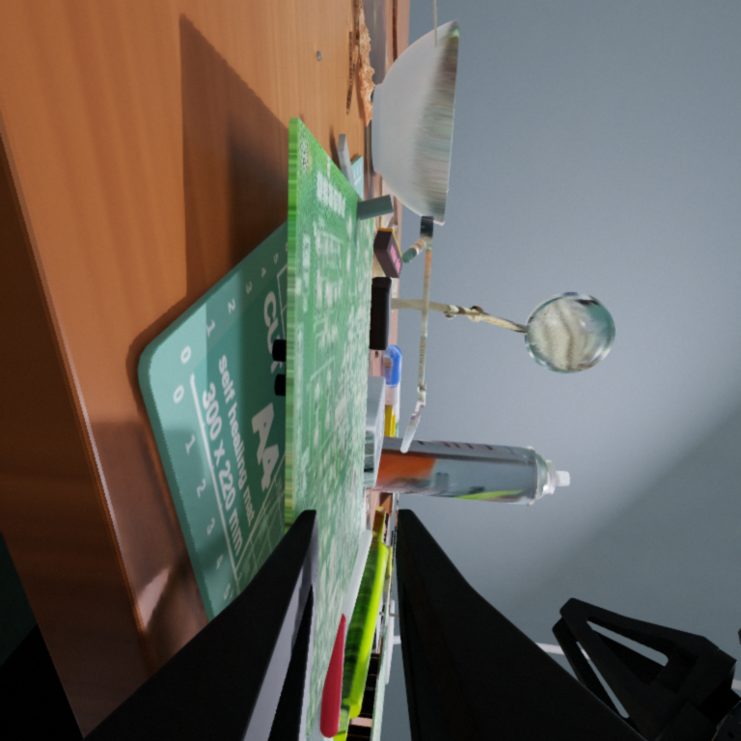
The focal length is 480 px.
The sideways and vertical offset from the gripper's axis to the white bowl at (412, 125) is 32 millimeters to the right and 85 millimeters up.
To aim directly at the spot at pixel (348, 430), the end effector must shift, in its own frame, down.
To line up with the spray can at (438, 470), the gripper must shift right.
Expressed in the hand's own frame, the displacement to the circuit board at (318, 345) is 8 millimeters to the left, 36 millimeters up and 22 millimeters forward.
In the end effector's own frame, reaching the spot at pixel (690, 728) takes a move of 164 millimeters to the right, 186 millimeters down and 52 millimeters forward.
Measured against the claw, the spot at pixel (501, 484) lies right.
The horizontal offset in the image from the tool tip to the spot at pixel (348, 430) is 3 millimeters to the left.
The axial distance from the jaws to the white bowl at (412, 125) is 215 millimeters.
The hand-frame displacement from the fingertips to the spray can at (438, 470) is 63 millimeters to the right, 157 millimeters down and 223 millimeters forward.
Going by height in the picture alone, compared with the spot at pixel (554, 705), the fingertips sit higher.
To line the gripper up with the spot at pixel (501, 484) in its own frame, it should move 111 millimeters to the right and 164 millimeters down.
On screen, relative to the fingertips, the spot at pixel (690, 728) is lower.
